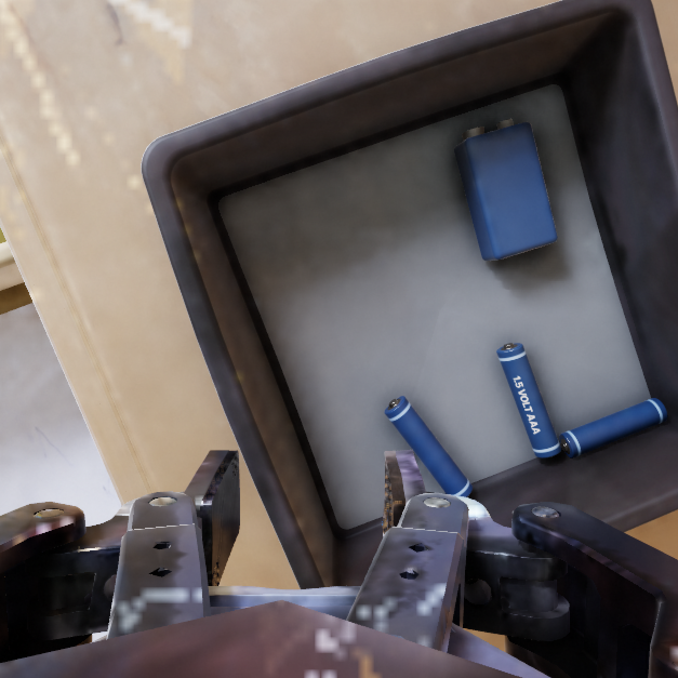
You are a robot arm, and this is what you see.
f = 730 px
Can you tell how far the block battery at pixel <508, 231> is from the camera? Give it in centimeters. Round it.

26 centimeters

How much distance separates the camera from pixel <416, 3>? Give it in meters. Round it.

0.27 meters

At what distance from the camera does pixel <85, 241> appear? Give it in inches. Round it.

10 inches

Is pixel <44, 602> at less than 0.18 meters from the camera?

Yes

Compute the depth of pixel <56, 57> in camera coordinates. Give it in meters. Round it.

0.26 meters

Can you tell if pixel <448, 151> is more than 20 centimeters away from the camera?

Yes

